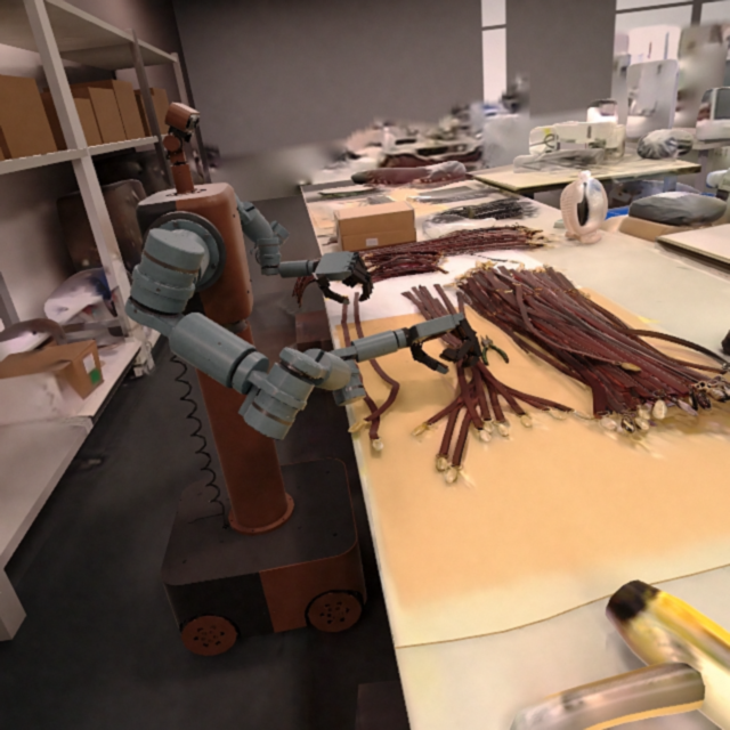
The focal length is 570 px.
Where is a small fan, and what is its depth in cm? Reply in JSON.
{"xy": [591, 208], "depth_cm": 214.8}
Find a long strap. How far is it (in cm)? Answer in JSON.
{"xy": [471, 411], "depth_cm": 113.3}
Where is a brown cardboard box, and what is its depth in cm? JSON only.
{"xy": [54, 376], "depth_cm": 243.0}
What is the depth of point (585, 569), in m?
0.74
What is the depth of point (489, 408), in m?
1.15
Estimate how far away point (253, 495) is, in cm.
154.0
